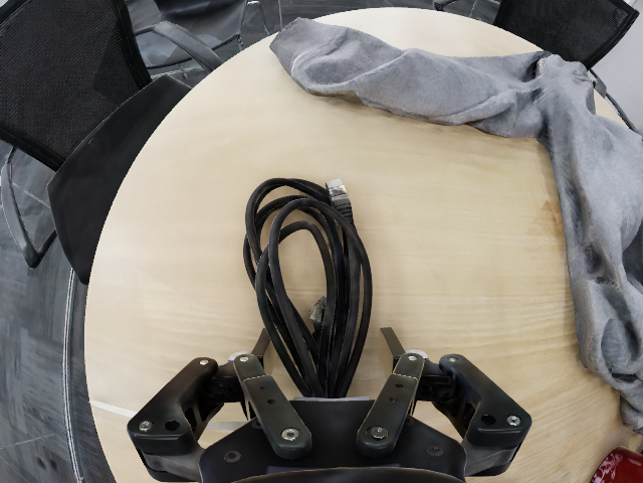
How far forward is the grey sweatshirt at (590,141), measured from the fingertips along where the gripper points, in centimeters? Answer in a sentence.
The grey sweatshirt at (590,141) lies ahead of the gripper tips, along the gripper axis, by 1.5 cm.
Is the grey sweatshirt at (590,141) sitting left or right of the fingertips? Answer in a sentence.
In this image, the grey sweatshirt at (590,141) sits on the gripper's right.
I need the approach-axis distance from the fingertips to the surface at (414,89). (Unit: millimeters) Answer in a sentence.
Looking down the gripper's axis, the fingertips are behind the surface at (414,89) by 57 mm.
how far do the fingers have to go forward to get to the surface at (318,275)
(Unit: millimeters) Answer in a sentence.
Only counting the approach direction, the surface at (318,275) is forward of the fingertip plane by 26 mm.
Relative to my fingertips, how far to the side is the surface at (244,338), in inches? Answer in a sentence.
Taken left-right from the claw, the surface at (244,338) is located 2.2 in to the left.
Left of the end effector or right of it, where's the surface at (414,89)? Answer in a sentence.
For alignment with the surface at (414,89), the direction of travel is right.
